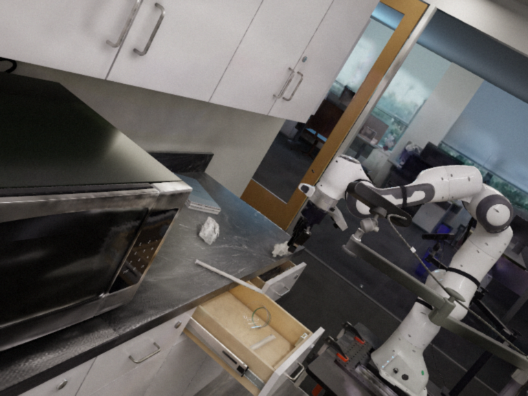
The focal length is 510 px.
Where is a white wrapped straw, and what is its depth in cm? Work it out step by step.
Position in the image: (225, 275)
Opposite edges: (195, 261), (262, 292)
Size in the image = sqrt((262 - 195)^2 + (292 - 261)^2) = 74 px
Real size ≈ 23.8 cm
Distance from the camera = focal length * real size / size in the image = 510 * 23.8 / 74 = 164.0 cm
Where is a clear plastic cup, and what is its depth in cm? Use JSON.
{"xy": [251, 313], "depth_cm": 173.9}
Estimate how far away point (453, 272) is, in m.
1.610
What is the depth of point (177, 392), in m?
1.903
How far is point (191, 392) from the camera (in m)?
2.119
